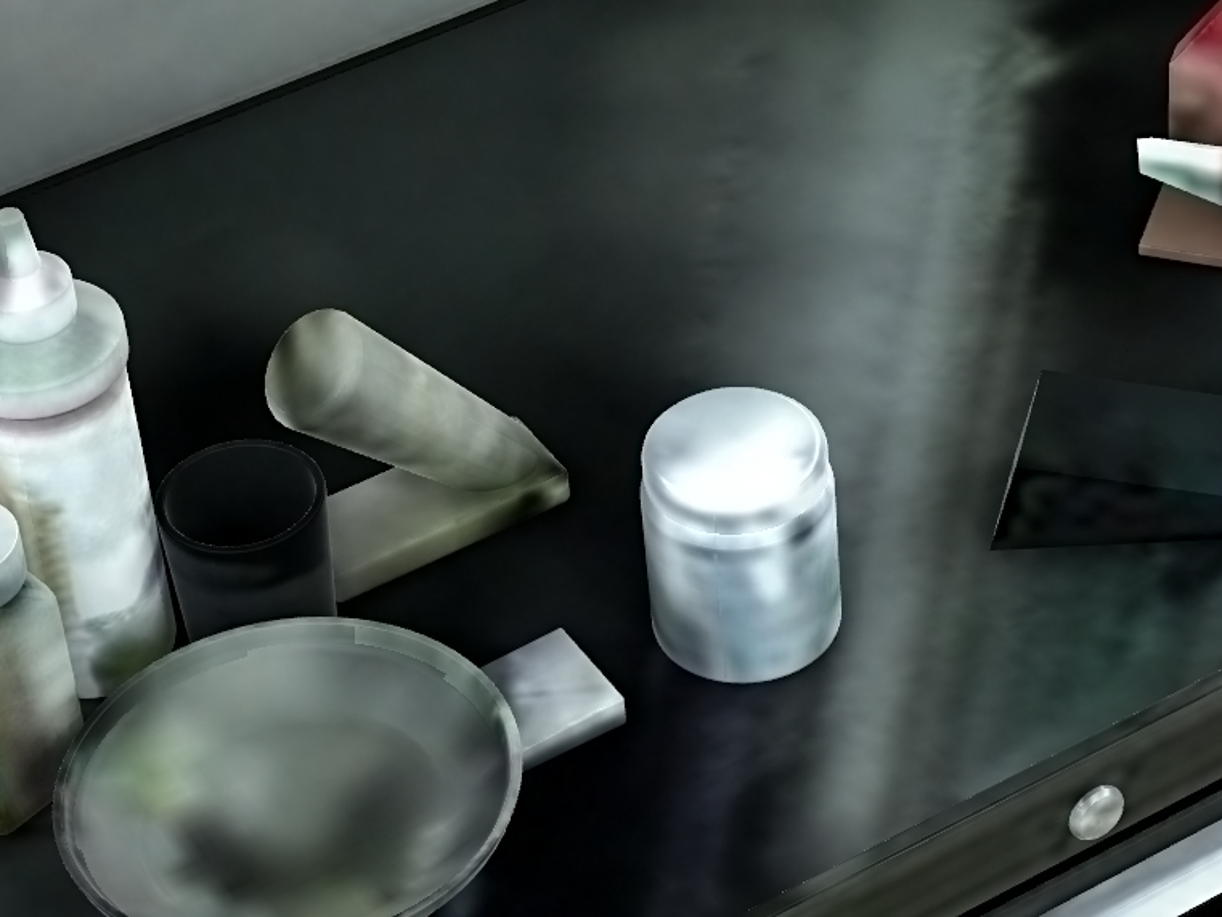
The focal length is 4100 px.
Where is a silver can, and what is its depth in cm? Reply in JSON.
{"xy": [721, 567], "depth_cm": 127.1}
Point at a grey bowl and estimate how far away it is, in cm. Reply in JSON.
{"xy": [363, 752], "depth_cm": 127.0}
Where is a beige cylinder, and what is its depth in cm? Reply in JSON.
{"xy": [313, 392], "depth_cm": 129.7}
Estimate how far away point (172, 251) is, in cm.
149.3
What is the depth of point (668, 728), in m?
1.290
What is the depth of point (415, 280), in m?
1.473
